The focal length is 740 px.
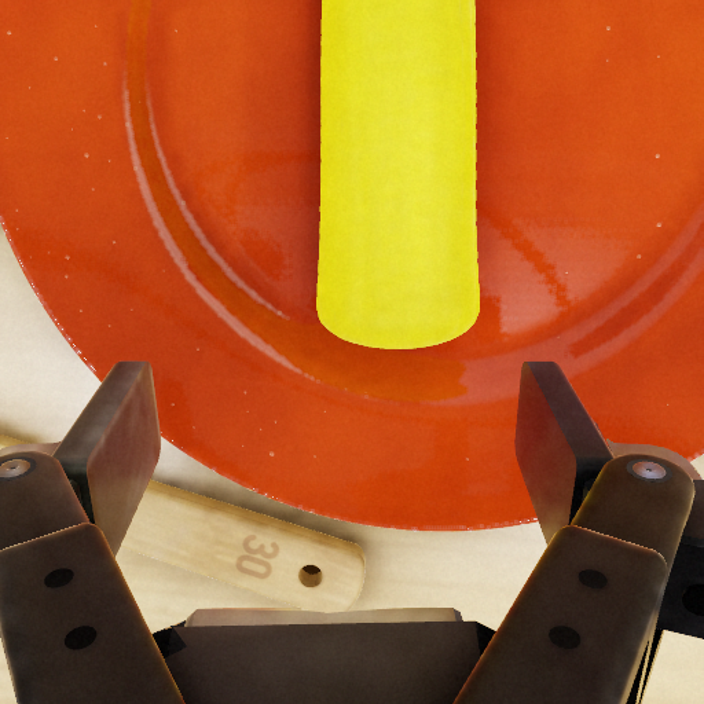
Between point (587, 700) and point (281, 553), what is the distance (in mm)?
182

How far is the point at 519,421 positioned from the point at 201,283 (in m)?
0.111

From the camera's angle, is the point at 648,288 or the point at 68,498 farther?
the point at 648,288

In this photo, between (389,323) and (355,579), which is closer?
(389,323)

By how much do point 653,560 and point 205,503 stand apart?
17.7cm

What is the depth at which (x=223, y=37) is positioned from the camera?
21.4 cm

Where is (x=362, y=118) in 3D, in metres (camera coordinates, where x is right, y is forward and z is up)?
(0.003, 0.181, 0.057)

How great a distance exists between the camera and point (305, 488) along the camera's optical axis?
216 mm

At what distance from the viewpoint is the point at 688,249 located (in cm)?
21.7

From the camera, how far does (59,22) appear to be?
20.1 cm

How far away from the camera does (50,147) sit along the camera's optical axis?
20.5 centimetres

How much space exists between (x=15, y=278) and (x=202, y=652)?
0.617ft

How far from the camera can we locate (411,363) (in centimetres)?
22.8

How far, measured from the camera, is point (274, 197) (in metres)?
0.221

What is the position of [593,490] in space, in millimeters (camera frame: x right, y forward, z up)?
(31, 97, -18)

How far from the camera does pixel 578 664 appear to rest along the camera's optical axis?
0.213 ft

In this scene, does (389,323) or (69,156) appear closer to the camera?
(389,323)

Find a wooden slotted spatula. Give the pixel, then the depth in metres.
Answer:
[248, 534], 0.234 metres
